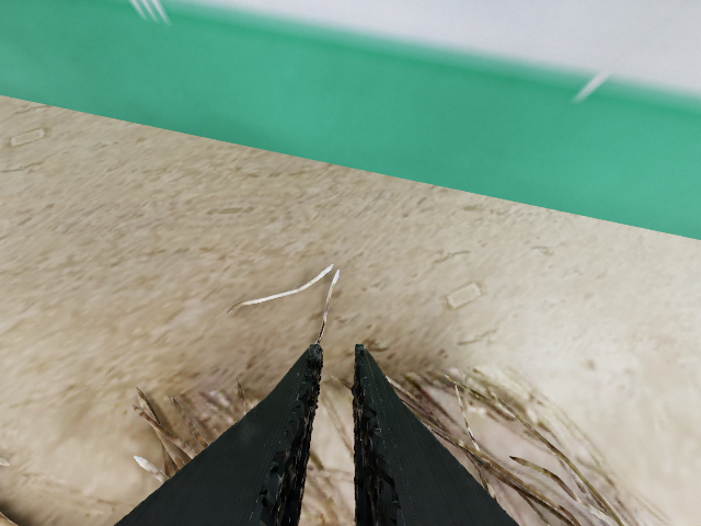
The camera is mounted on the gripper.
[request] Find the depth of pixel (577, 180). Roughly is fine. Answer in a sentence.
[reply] Its depth is about 0.17 metres.
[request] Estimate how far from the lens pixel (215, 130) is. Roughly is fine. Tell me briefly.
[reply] Depth: 0.20 metres.
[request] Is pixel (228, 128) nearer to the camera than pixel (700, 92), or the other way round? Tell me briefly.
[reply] Looks like pixel (700, 92).
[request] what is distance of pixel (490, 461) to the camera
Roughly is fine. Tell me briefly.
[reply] Approximately 0.13 metres.
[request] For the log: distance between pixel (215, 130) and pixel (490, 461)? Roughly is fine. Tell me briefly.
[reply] 0.30 metres
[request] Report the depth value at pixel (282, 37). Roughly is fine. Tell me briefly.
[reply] 0.12 metres.
